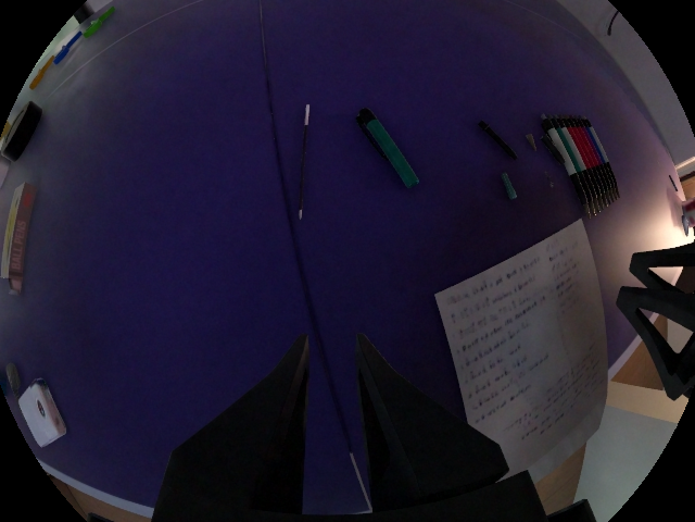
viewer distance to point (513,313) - 17.7cm
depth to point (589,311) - 18.3cm
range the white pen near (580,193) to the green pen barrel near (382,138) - 24.0cm
